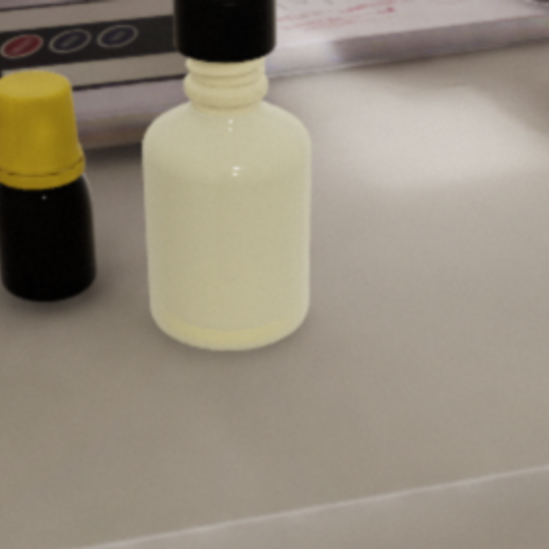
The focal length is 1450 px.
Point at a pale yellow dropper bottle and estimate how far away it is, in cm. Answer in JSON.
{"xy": [201, 160], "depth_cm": 32.7}
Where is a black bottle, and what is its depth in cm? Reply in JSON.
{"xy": [55, 215], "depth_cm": 35.8}
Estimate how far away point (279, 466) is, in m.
0.316
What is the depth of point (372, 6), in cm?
53.2
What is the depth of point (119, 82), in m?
0.450
